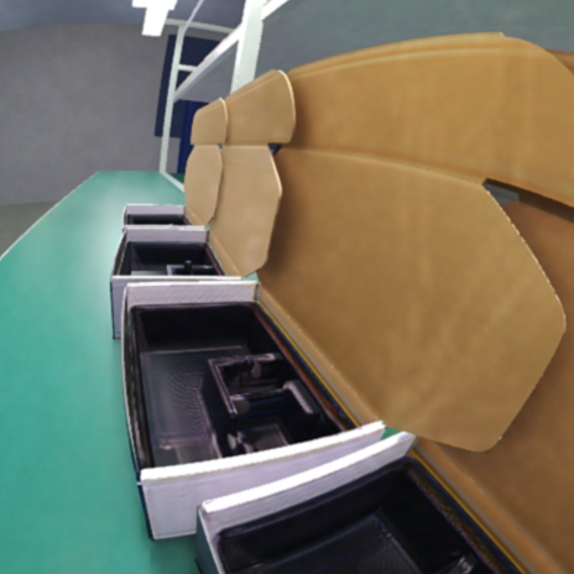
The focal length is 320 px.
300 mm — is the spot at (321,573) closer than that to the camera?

yes

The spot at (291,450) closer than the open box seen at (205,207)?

yes

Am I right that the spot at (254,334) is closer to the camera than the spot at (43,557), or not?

no

